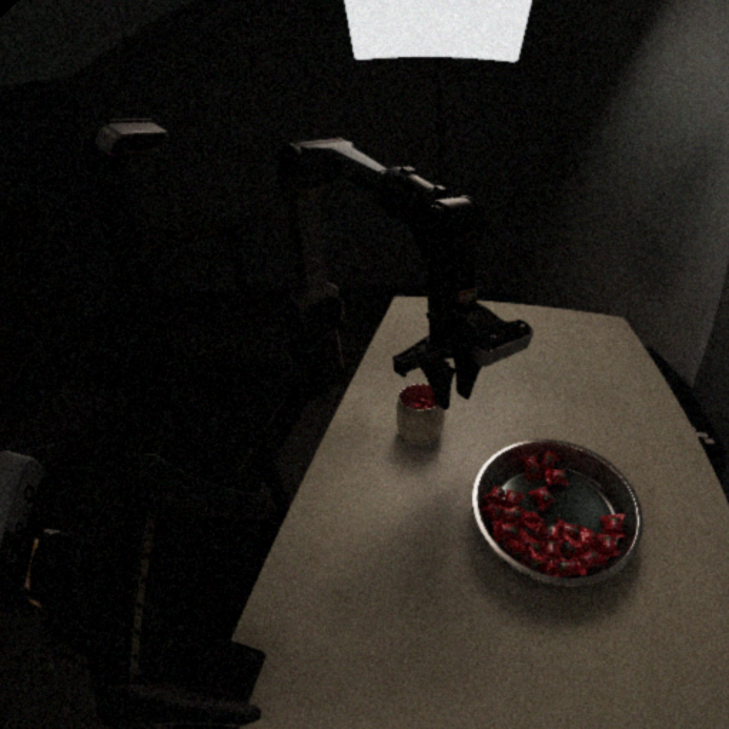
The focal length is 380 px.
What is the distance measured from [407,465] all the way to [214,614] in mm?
574

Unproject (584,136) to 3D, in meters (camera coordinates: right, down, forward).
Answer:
(0.975, -1.095, 1.342)

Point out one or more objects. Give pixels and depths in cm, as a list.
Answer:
- steel bowl [587, 500]: 43.5 cm
- small steel cup [414, 420]: 53.6 cm

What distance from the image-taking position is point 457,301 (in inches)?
15.94

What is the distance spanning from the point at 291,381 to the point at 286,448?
1.024 meters

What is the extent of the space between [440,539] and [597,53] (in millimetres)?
1889

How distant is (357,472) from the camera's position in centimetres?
53.1

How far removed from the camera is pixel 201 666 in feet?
0.919

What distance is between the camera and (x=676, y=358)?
0.970 m

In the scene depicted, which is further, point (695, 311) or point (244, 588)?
point (695, 311)

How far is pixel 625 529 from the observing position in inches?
14.61

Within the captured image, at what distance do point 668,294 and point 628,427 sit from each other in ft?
2.637

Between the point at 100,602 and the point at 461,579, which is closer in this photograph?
the point at 100,602

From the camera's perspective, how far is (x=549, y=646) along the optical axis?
0.921ft

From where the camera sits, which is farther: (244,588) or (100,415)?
(244,588)

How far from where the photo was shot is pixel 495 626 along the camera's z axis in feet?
1.029

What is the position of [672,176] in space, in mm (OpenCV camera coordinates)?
(977, -663, 853)

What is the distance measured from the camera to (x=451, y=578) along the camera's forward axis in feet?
1.225
